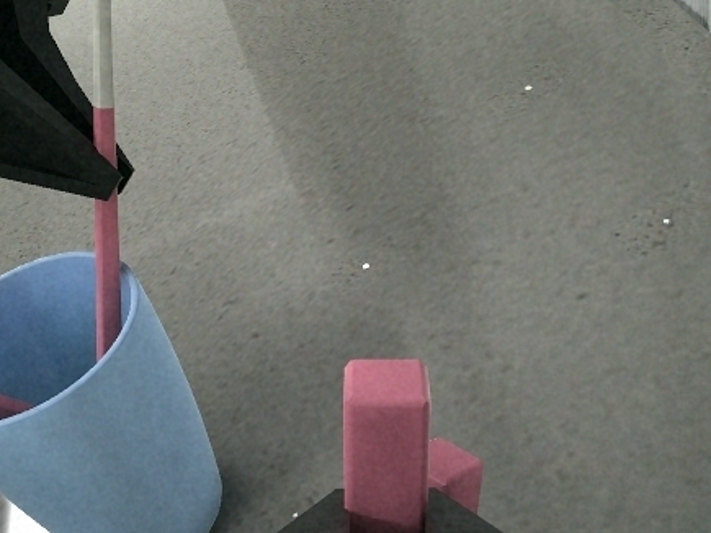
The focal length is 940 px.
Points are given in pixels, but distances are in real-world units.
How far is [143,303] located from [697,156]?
0.28 meters

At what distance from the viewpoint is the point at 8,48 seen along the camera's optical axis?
306mm

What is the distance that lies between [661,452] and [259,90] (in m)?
0.37

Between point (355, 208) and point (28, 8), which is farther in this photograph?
point (355, 208)

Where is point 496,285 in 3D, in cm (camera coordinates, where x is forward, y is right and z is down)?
(41.7, 6.2, 0.8)

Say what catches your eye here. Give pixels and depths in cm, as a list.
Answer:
- stick (102,18): 28.0 cm

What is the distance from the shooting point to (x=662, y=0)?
0.55 metres

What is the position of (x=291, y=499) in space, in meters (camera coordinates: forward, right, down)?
(0.363, -0.024, 0.089)

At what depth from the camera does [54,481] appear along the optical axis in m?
0.30

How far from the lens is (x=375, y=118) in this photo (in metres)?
0.55

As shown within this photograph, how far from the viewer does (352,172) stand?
512 millimetres

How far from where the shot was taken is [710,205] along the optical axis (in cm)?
41.6

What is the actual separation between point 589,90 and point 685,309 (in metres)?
0.17

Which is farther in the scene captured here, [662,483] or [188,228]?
[188,228]

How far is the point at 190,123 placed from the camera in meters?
0.60

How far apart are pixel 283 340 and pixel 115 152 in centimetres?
15.4

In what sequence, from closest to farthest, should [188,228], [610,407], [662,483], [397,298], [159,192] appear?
[662,483] < [610,407] < [397,298] < [188,228] < [159,192]

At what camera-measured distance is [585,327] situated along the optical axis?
0.38 m
